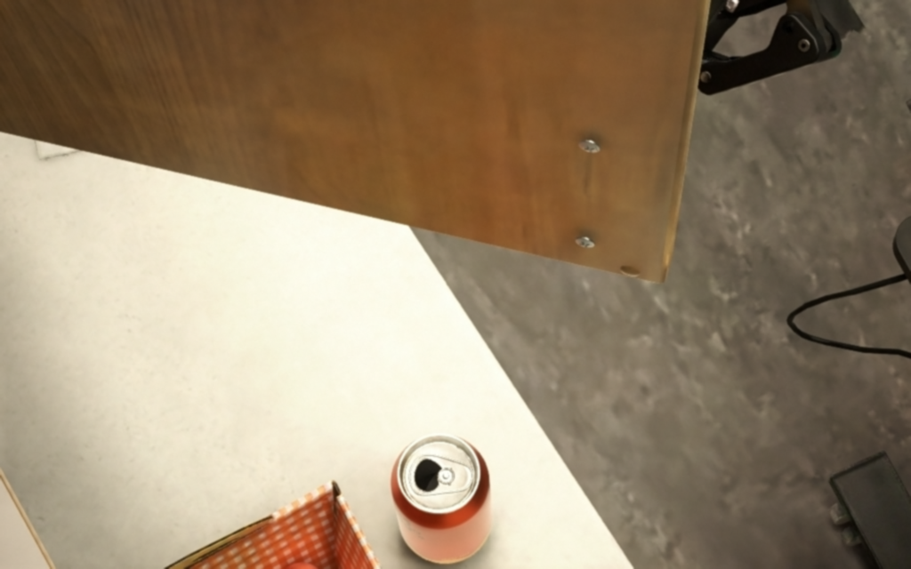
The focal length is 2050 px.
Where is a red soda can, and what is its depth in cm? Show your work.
Position in the image: (431, 514)
Edge pixels: (394, 502), (490, 494)
Span in the image = √((490 − 394)² + (502 − 494)²) = 96 px
Real span ≈ 6.4 cm
Depth = focal length × real span / span in the image = 2050 × 6.4 / 96 = 136.7 cm
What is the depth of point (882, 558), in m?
2.225
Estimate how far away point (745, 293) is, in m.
2.430
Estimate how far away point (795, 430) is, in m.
2.364
